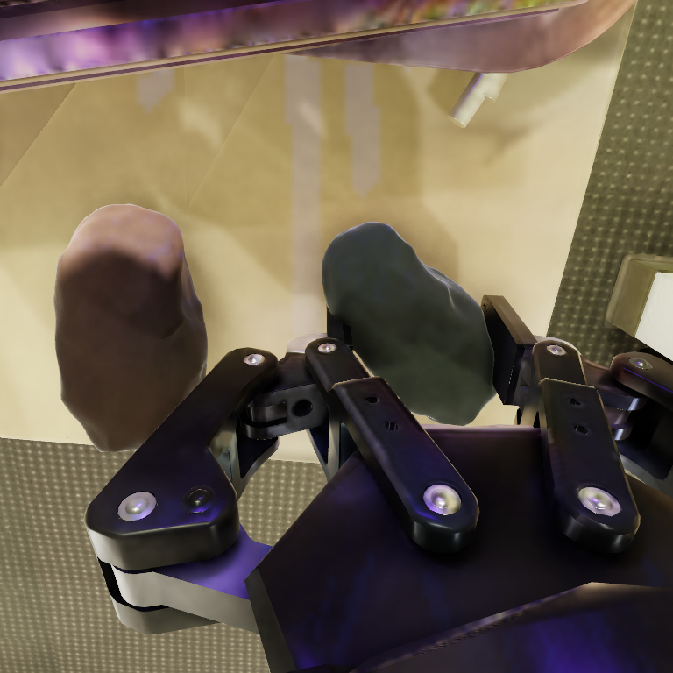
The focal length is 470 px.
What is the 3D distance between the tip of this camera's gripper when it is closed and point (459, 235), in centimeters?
3.4

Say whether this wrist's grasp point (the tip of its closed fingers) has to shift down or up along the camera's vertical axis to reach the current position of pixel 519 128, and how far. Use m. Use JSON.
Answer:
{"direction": "up", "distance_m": 0.062}

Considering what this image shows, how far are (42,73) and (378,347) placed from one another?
11.5 cm

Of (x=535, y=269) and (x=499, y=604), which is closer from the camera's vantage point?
(x=499, y=604)

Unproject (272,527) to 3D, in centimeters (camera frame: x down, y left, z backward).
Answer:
(49.3, 16.3, -120.7)

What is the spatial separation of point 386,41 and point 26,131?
0.124 meters

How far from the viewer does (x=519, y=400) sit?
0.442 feet

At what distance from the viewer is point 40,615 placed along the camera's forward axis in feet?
4.387

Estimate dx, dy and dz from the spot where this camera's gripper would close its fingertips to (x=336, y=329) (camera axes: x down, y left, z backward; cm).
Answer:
(0.6, 2.7, 3.3)

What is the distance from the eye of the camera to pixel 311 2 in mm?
115

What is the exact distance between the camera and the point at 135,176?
165mm

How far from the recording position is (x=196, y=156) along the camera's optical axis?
0.162m

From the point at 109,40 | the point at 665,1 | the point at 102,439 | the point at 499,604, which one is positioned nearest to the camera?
the point at 499,604

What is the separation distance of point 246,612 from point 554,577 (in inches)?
1.85

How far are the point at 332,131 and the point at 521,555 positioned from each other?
0.138 meters

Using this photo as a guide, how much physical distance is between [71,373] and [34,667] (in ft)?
5.967

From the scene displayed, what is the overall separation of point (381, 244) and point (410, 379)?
0.041 meters

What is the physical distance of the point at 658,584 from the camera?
6.8 cm

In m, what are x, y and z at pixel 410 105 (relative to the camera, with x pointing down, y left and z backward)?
(-0.077, -0.025, -0.156)

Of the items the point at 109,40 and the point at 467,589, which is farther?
the point at 109,40

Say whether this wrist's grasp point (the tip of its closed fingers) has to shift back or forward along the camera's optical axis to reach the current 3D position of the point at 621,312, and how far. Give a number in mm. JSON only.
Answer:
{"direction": "forward", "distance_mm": 781}

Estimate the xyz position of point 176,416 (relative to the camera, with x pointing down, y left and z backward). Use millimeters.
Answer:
(16, 32, -95)

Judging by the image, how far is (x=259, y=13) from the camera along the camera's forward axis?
0.116 m

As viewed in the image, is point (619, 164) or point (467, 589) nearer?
point (467, 589)

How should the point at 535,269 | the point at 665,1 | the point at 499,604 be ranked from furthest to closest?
the point at 665,1
the point at 535,269
the point at 499,604

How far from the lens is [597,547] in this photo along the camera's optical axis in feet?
0.232

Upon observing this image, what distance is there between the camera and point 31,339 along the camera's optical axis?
0.616 ft
